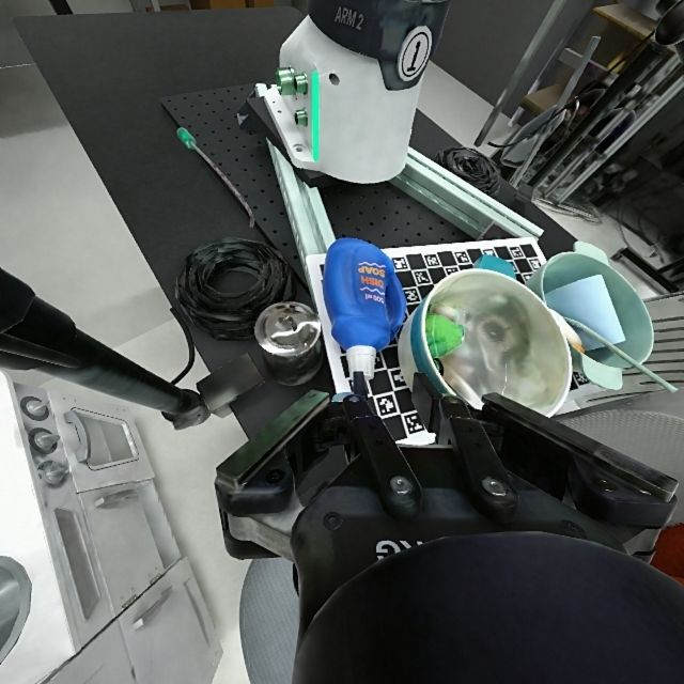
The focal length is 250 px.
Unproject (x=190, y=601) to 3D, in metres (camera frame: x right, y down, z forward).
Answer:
(-0.395, 0.677, 0.651)

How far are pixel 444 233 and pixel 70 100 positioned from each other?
62.3 cm

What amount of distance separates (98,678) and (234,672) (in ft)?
1.722

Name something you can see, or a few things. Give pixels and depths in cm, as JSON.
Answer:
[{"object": "blue bottle", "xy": [348, 280], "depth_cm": 20.8}, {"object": "toy oven door", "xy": [106, 441], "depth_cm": 68.5}, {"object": "light green spoon", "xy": [652, 375], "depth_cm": 19.7}, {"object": "lidded cylindrical container", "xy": [273, 331], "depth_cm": 20.9}]

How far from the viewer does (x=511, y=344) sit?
0.803 feet

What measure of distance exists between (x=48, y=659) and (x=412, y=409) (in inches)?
26.20

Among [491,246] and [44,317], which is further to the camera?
[491,246]

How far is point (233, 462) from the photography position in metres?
0.078

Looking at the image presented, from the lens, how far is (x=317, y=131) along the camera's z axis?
27.6cm

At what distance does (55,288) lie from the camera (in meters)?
1.046

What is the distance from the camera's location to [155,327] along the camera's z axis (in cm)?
104.4

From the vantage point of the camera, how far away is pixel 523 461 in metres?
0.111

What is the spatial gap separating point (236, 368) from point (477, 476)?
0.220 m

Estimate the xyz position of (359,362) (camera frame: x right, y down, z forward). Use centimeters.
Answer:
(1.4, 1.6, 19.4)

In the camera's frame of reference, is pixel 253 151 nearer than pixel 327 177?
No

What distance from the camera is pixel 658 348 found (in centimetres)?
38.9

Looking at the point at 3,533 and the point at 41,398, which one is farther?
the point at 41,398

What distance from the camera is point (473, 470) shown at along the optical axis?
0.244ft
